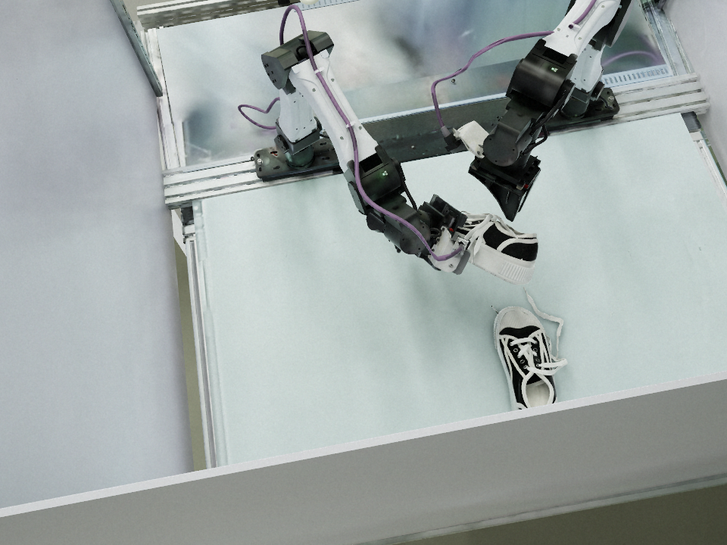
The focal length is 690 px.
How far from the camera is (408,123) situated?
1.570 metres

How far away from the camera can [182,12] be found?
1735mm

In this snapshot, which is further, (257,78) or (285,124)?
(257,78)

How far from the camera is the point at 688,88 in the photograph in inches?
62.42

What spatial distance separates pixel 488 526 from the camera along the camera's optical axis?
124.2 cm

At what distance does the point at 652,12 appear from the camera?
5.543 ft

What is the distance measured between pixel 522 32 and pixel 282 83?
2.599ft

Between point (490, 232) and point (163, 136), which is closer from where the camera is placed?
point (490, 232)

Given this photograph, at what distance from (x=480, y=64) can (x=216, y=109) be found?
628 millimetres

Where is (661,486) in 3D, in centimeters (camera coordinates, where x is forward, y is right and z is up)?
(126.8, 54.0, -38.8)

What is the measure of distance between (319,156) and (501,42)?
23.40 inches

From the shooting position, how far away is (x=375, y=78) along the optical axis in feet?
5.343

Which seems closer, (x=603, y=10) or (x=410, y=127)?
(x=603, y=10)

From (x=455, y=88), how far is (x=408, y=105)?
118mm

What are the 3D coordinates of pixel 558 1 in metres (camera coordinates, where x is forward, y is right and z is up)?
(1.703, 0.476, 0.662)

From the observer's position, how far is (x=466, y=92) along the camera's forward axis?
160.2cm

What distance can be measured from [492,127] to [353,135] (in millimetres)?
583

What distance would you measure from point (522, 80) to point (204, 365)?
0.810 meters

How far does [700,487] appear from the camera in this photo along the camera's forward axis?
1.257 m

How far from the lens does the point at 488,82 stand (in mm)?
1612

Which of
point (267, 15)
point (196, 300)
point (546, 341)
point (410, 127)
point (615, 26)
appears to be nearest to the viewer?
point (615, 26)

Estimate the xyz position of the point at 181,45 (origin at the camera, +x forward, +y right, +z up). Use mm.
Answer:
(1690, -449, 558)

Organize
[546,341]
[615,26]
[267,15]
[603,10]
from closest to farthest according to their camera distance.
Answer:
[603,10] < [615,26] < [546,341] < [267,15]
